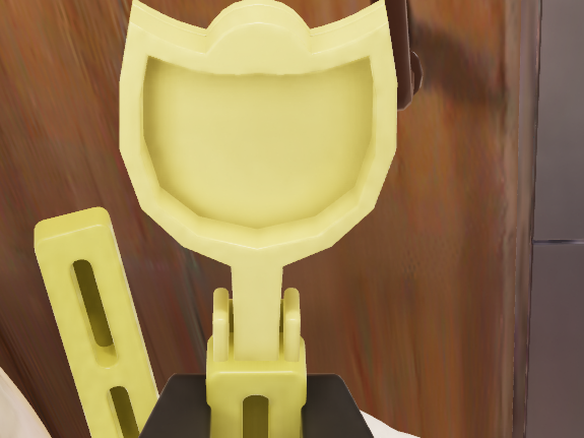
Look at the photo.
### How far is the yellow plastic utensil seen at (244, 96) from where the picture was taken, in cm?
about 11 cm

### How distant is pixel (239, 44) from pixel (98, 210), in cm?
about 6 cm

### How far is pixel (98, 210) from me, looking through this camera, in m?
about 0.16 m

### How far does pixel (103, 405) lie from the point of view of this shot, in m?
about 0.17 m

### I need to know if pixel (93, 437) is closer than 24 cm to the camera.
yes

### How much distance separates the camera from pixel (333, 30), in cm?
about 11 cm

